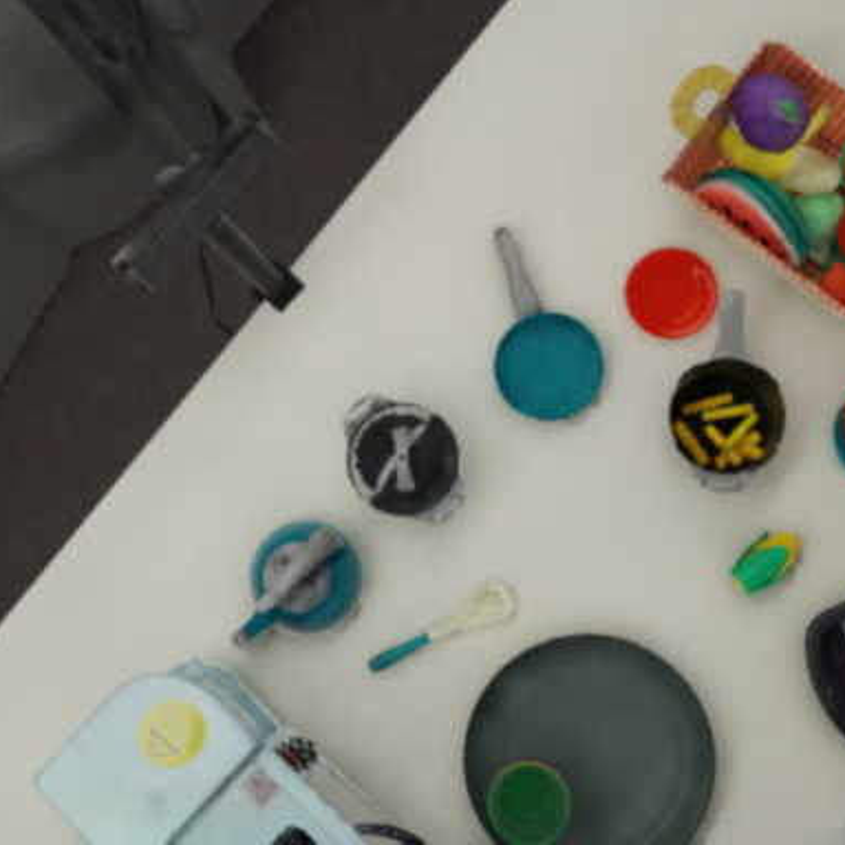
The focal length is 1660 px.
How far into the scene is the cream toy food at (x=813, y=168), counting from the camera?
~1.66 meters.
How far should the jaws open to grab the purple toy fruit at (x=755, y=102)?
~0.08 meters.
How wide does the red saucer at (x=671, y=301) measure?
~0.10 meters.
How long would a straight line from the red saucer at (x=671, y=301) to the purple toy fruit at (x=755, y=102) be?
~0.23 meters.
